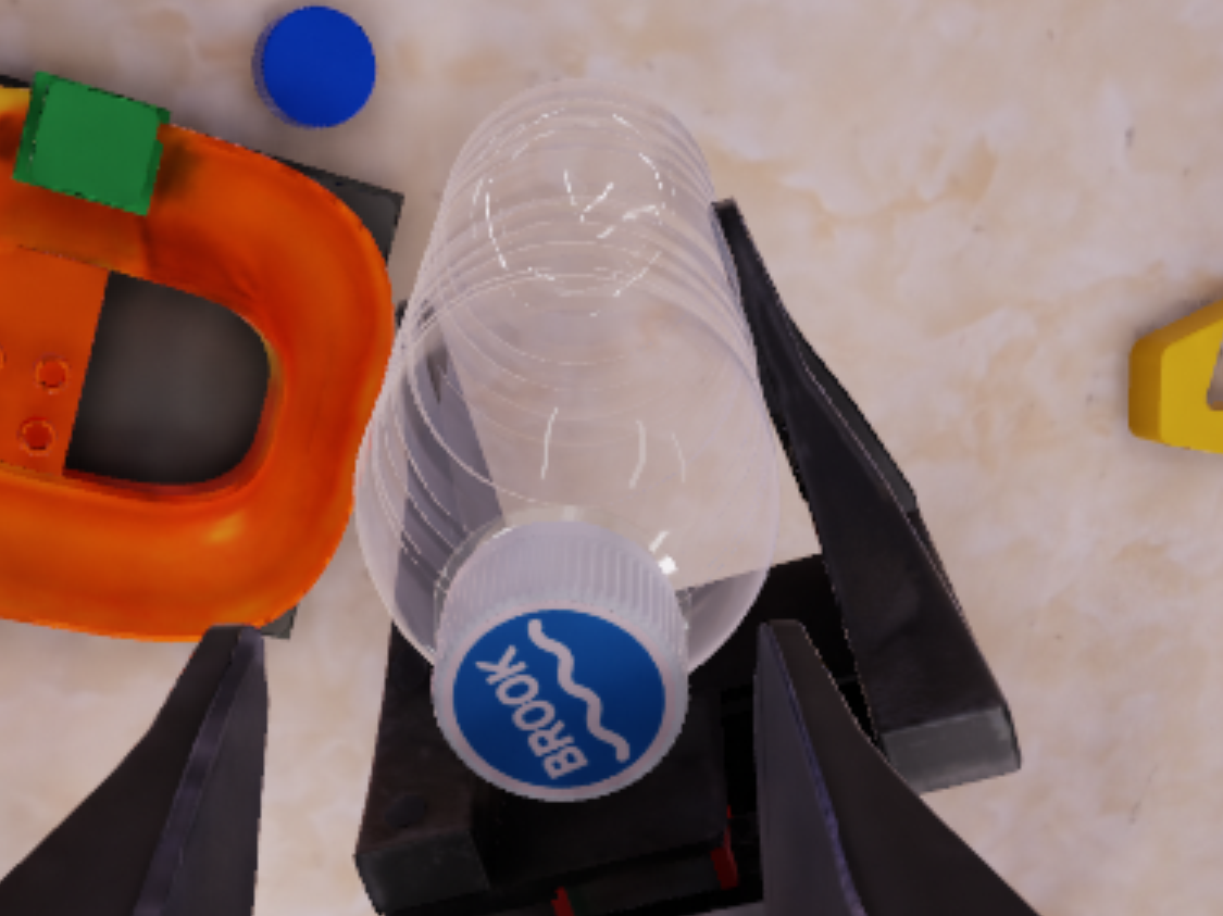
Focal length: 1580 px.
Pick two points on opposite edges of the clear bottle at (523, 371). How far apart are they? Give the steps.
Actual size ≈ 5.2 cm
Edges: (388, 368), (756, 377)
Size in pixels = √((756 - 388)² + (377 - 368)²) = 368 px
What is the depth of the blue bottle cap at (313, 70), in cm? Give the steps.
Actual size ≈ 3.0 cm
Edges: (313, 6), (313, 129)
Size in pixels = 129 - 6 = 123 px
Depth = focal length · actual size / size in pixels = 1580 · 3.0 / 123 = 38.5 cm
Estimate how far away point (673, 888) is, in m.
0.263
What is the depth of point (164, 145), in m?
0.381
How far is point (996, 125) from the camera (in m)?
0.483
